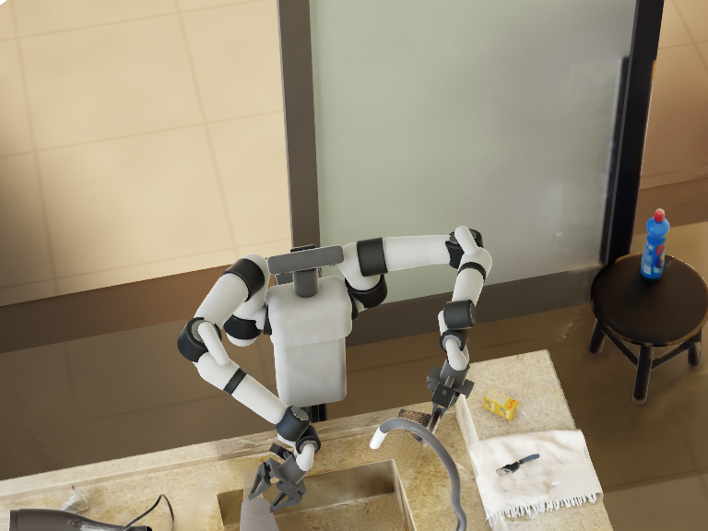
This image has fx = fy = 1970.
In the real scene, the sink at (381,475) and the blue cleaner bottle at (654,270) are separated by 1.55m, point to point.
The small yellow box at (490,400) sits 4.59m from the camera.
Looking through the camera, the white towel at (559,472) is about 4.50m away.
